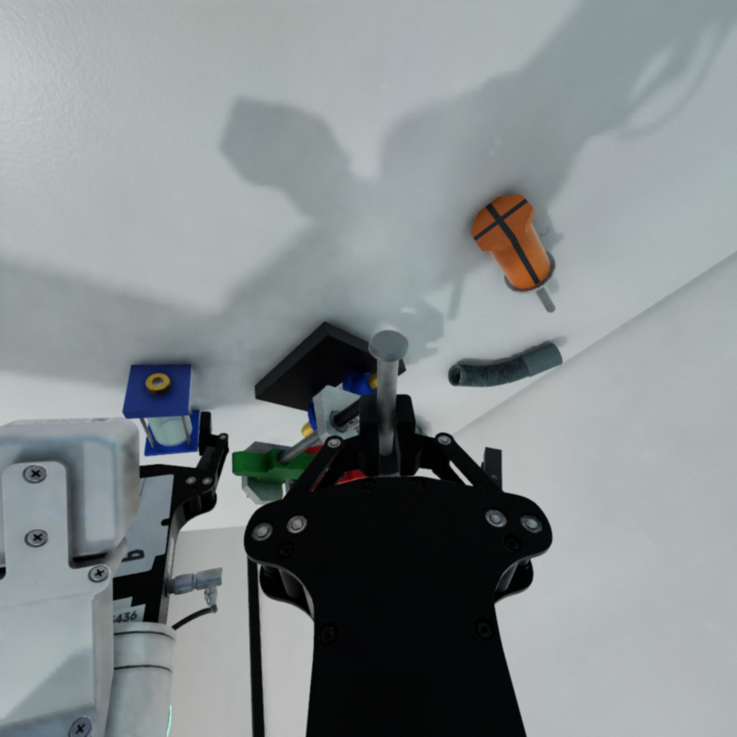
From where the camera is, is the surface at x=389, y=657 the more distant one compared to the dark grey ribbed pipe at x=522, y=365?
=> No.
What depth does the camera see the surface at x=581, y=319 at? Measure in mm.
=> Roughly 401 millimetres.
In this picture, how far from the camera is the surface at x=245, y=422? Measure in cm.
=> Roughly 41.9 centimetres.
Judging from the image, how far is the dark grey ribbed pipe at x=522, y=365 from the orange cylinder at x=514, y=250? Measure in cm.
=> Roughly 21.2 centimetres.
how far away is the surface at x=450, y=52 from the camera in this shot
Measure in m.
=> Roughly 0.173 metres.
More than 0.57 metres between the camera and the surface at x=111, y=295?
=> No.
